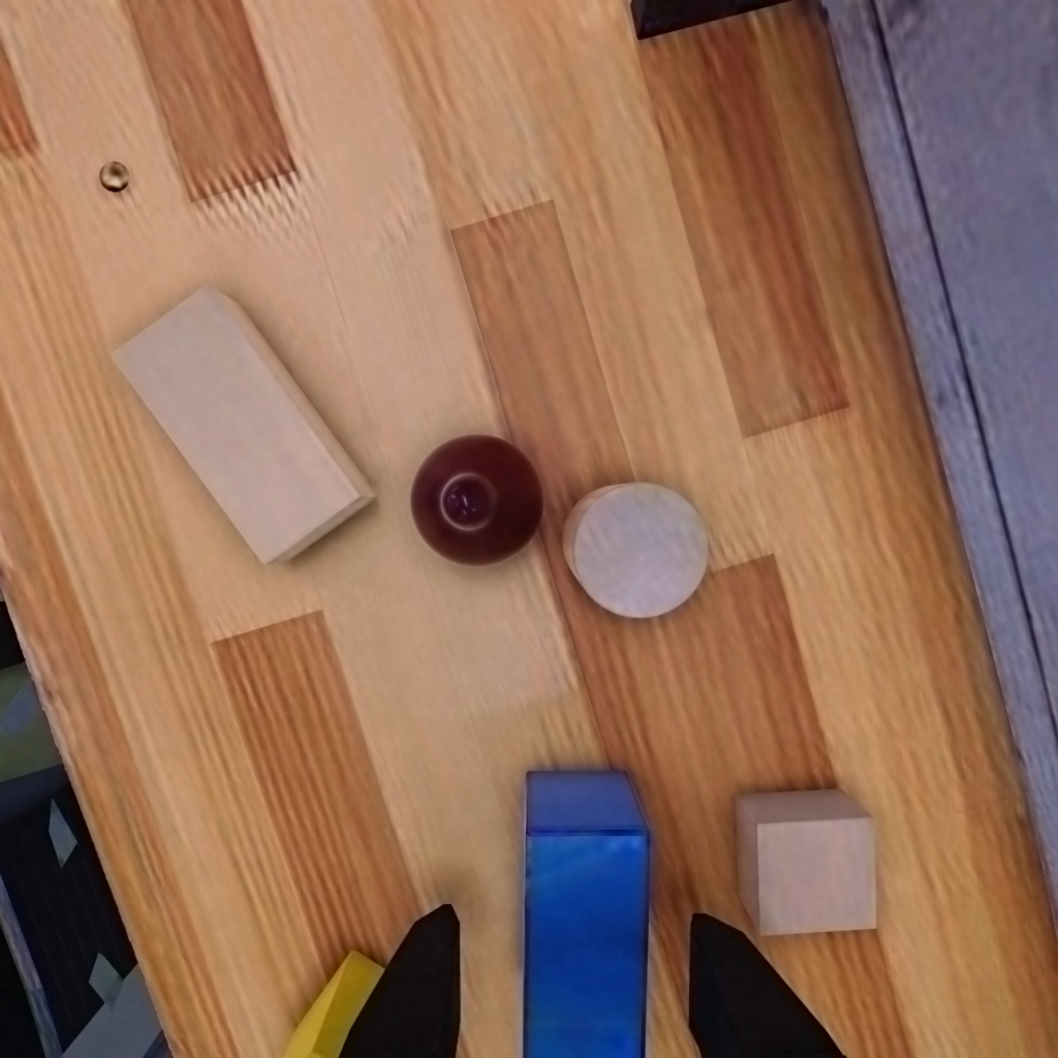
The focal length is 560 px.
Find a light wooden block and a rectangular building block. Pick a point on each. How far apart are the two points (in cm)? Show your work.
Light wooden block: pixel (274, 442), depth ≈ 13.1 cm
Rectangular building block: pixel (601, 1018), depth ≈ 12.7 cm
Offset in the image plane ≈ 15.2 cm
Depth offset = 13.1 - 12.7 = 0.4 cm
Total distance = √(offset in the image plane² + depth offset²) = √(15.2² + 0.4²) = 15.2 cm
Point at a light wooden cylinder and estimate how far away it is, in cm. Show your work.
Pixel: (648, 537)
Opposite edges: (563, 550), (708, 550)
Size in the image = 708 - 563 = 145 px
Real size ≈ 3.3 cm
Distance from the camera = focal length × real size / size in the image = 560 × 3.3 / 145 = 12.7 cm
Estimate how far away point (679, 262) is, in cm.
14.5
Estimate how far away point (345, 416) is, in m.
0.146
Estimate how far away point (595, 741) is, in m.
0.152
